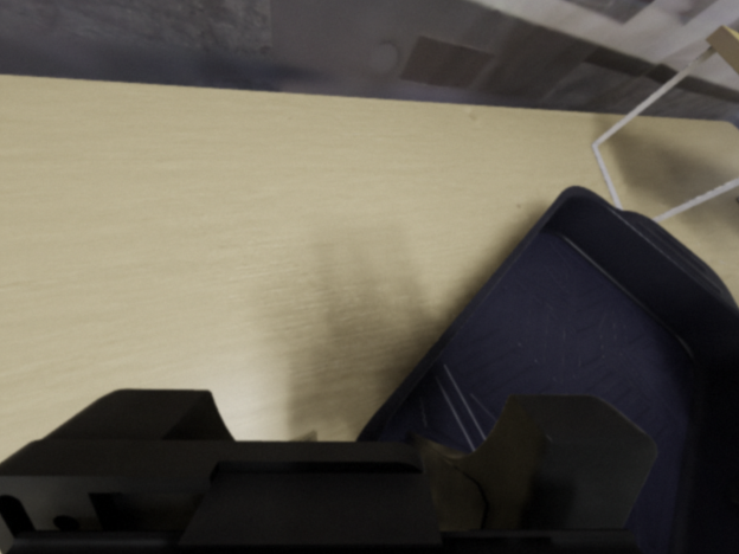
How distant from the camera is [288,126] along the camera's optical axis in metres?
0.289

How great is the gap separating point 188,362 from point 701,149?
1.051 meters

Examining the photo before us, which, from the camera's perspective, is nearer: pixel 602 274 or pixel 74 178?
pixel 74 178

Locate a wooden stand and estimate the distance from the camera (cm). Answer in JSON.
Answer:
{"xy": [738, 51], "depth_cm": 27.0}

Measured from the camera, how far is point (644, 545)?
19.2cm

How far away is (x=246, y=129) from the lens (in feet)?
0.895

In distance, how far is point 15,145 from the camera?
0.211m

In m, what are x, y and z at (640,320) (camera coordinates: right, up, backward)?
(0.331, -0.052, -0.288)

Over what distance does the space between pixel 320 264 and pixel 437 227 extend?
0.143m

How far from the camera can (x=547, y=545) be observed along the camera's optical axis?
0.103 ft

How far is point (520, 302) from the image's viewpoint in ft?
0.854

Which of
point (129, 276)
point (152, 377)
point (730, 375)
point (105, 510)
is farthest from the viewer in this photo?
point (730, 375)

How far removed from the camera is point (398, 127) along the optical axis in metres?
0.334

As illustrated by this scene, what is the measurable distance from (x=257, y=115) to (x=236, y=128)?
0.033 m

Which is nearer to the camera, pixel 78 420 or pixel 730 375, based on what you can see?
pixel 78 420

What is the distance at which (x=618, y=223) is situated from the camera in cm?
27.1

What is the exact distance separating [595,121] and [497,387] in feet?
1.985

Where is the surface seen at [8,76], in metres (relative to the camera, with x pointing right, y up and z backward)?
(-0.344, 0.192, -0.235)
